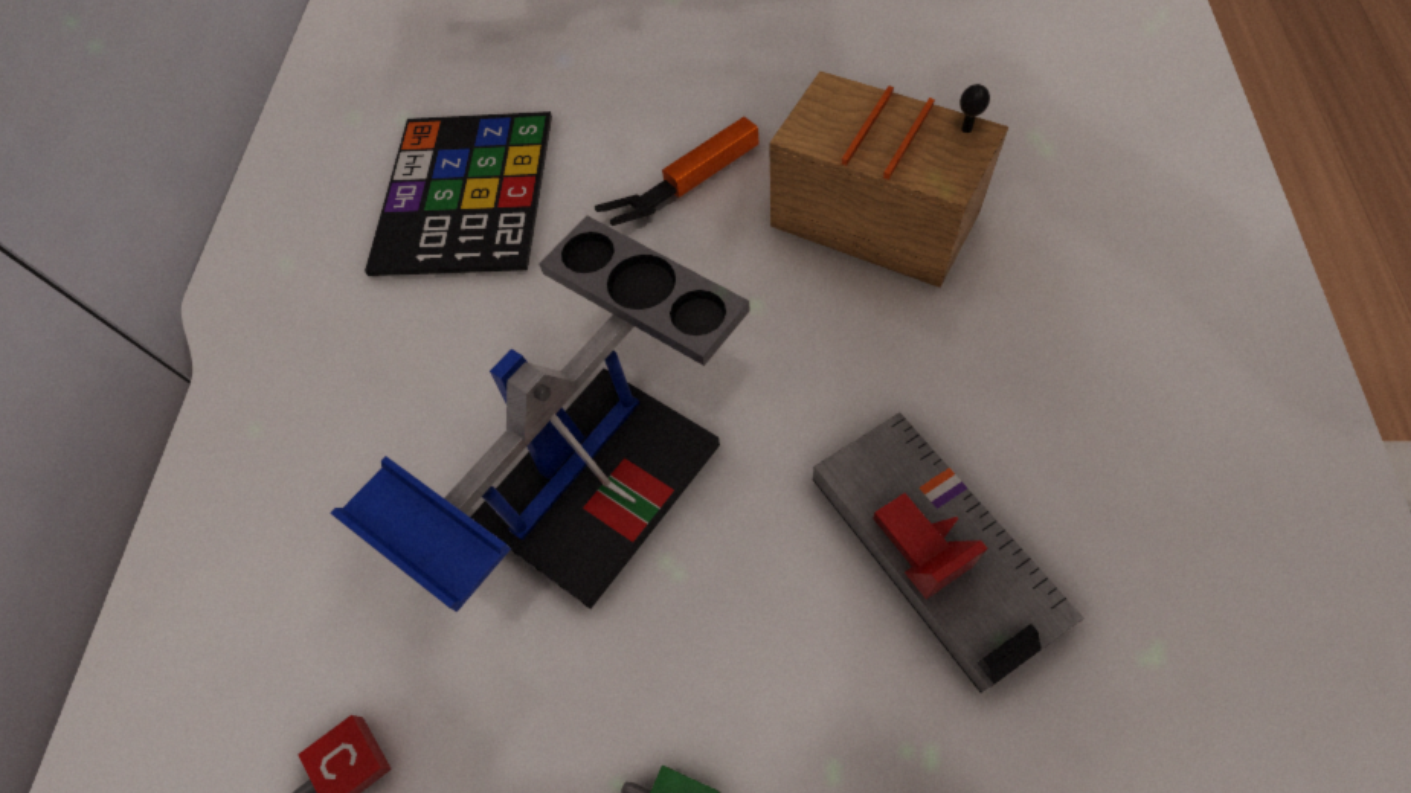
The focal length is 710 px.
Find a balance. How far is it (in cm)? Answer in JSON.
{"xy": [578, 531], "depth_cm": 31.2}
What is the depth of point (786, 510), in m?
0.319
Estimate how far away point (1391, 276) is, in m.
1.225
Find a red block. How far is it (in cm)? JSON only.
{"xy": [340, 755], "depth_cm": 27.8}
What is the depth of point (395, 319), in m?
0.378
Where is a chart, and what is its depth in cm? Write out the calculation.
Pixel: (462, 209)
Opposite edges: (386, 196), (539, 190)
Size in the image = sqrt((539 - 386)^2 + (196 - 190)^2) = 153 px
Real size ≈ 9.1 cm
Distance from the camera = focal length * real size / size in the image = 710 * 9.1 / 153 = 42.2 cm
